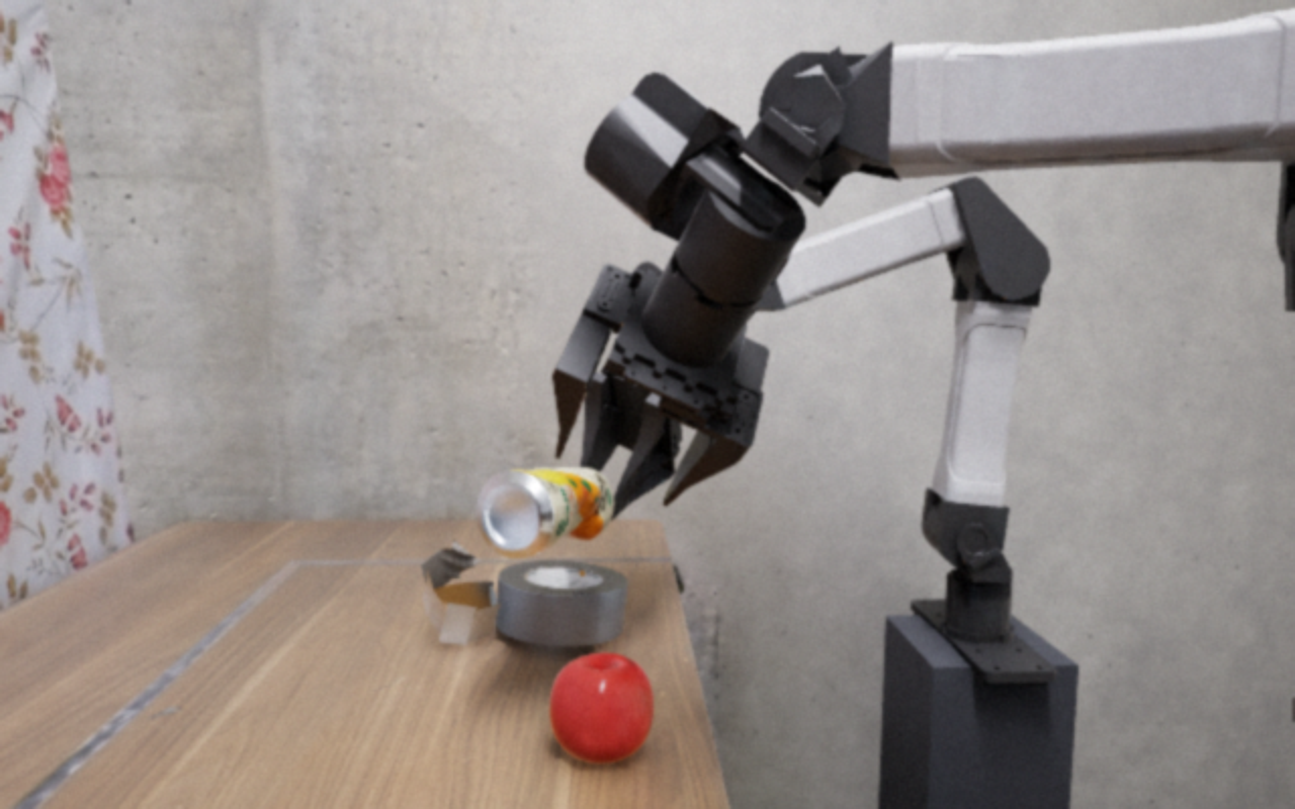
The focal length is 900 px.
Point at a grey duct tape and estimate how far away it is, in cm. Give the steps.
Position in the image: (579, 601)
Edge pixels: (425, 589), (625, 606)
Size in pixels = sqrt((625 - 425)^2 + (606 - 589)^2) = 201 px
True size ≈ 19.5 cm
Distance from the camera = focal length * true size / size in pixels = 900 * 19.5 / 201 = 87.3 cm
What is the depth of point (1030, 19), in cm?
135.1
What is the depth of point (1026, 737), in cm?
85.1
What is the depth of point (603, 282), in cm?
58.0
